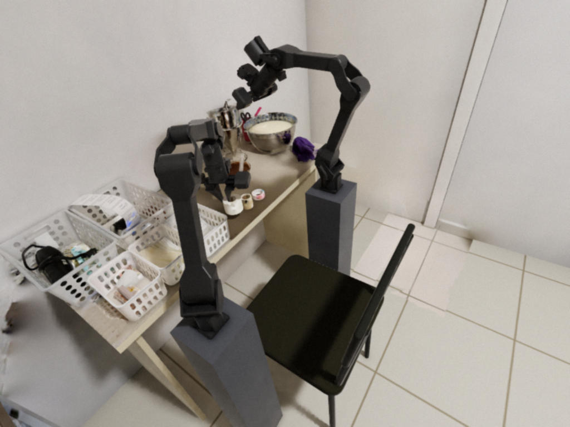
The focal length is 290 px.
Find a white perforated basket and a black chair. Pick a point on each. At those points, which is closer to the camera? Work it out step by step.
White perforated basket: pixel (57, 289), depth ≈ 68.4 cm
Black chair: pixel (337, 317), depth ≈ 97.7 cm
Compare the depths: 68.4 < 97.7
Closer: white perforated basket
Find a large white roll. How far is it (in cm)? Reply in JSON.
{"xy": [235, 207], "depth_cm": 93.4}
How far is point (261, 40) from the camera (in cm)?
89.8
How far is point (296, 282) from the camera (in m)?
1.103
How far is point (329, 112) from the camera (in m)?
1.862
